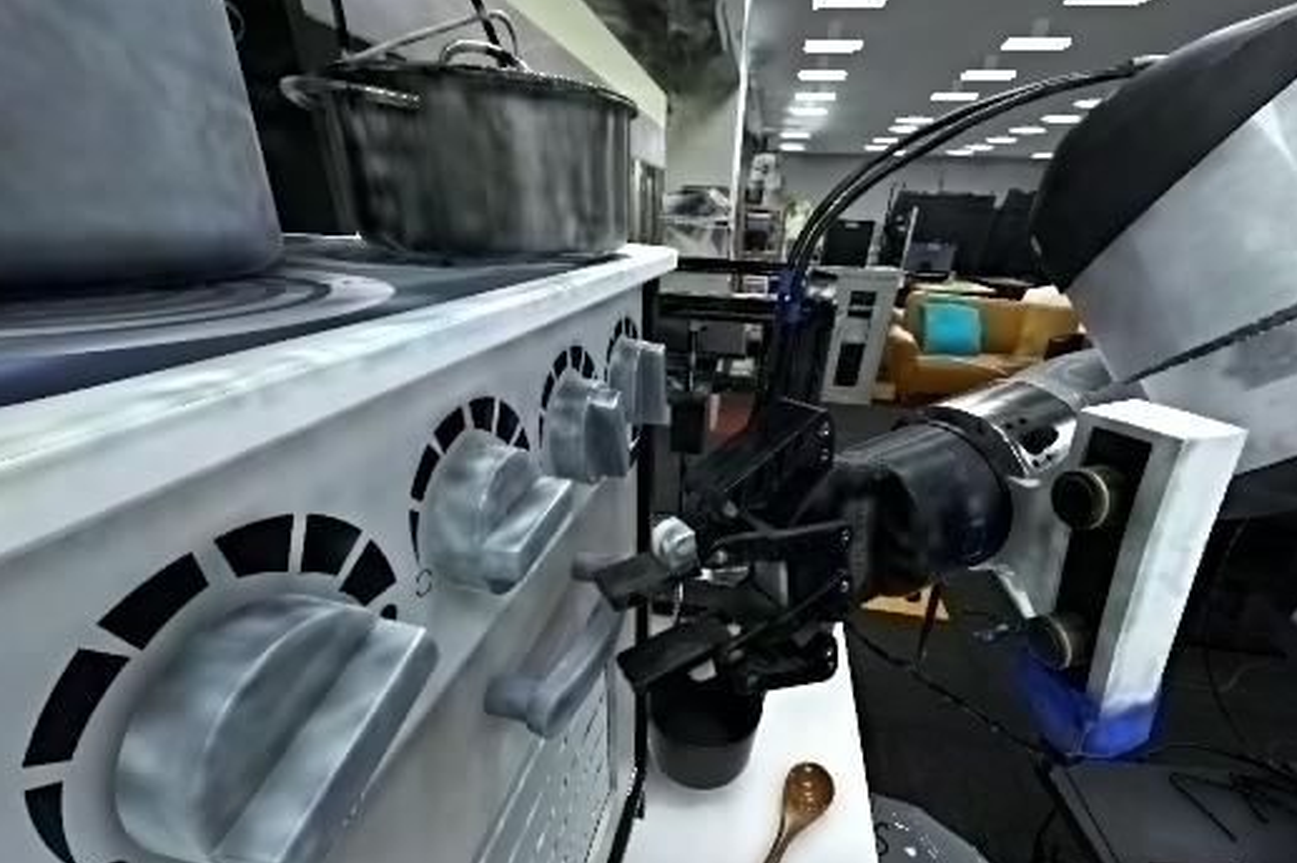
What's the camera depth reading for the steel pot at (430, 169)? Approx. 0.170 m
Say which is more distant from the camera: the wooden spoon or the stove knob at (244, 706). The wooden spoon
Guess the length of the steel pot at (430, 169). Approx. 0.104 m
